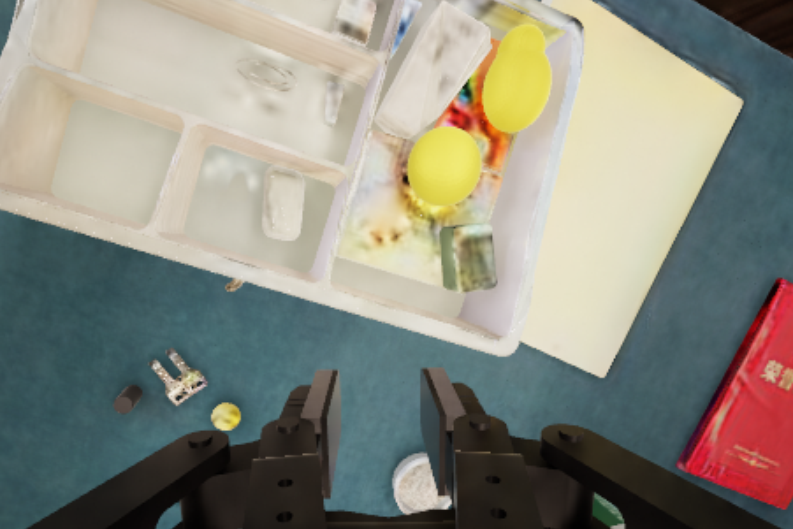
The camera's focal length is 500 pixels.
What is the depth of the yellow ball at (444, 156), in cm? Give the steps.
Actual size ≈ 3.2 cm
Edges: (444, 126), (444, 206)
Apparent size = 206 - 126 = 80 px
Depth = focal length * actual size / apparent size = 500 * 3.2 / 80 = 20.0 cm
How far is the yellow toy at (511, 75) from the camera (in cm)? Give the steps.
Actual size ≈ 2.7 cm
Edges: (490, 66), (550, 92)
Apparent size = sqrt((550 - 490)^2 + (92 - 66)^2) = 65 px
Depth = focal length * actual size / apparent size = 500 * 2.7 / 65 = 20.8 cm
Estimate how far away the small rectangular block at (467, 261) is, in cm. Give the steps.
Actual size ≈ 3.0 cm
Edges: (464, 223), (470, 291)
Apparent size = sqrt((470 - 464)^2 + (291 - 223)^2) = 68 px
Depth = focal length * actual size / apparent size = 500 * 3.0 / 68 = 22.1 cm
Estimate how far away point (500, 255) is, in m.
0.234
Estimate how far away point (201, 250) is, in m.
0.180
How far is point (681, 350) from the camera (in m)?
0.507
